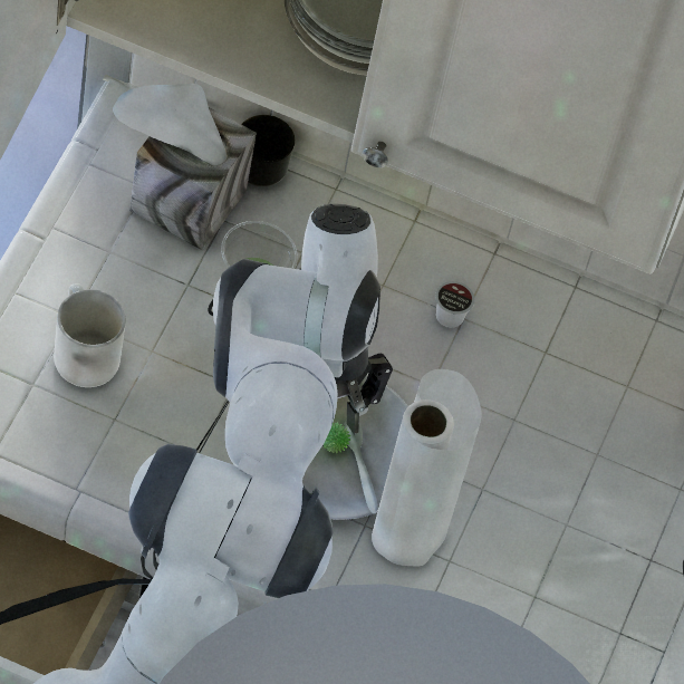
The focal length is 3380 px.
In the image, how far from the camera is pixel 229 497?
11.446ft

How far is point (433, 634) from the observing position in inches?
89.69

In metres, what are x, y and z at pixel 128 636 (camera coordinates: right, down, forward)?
(-0.221, 0.306, 3.515)

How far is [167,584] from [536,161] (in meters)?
0.640

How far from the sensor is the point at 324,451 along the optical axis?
4.179 m

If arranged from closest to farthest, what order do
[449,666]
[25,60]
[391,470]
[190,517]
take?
[449,666]
[190,517]
[25,60]
[391,470]

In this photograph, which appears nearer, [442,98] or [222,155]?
[442,98]

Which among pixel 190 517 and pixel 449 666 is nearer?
pixel 449 666

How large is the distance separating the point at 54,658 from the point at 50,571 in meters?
0.122

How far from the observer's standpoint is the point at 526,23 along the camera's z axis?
3539 mm

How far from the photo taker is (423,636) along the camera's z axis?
7.477 feet

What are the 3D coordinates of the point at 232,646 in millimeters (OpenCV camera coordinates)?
(-72, 202, 2244)

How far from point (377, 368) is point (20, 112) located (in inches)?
22.00

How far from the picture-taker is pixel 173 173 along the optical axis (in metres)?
4.224

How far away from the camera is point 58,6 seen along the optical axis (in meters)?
3.783

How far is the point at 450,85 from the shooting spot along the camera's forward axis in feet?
12.036

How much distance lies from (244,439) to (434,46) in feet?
1.570
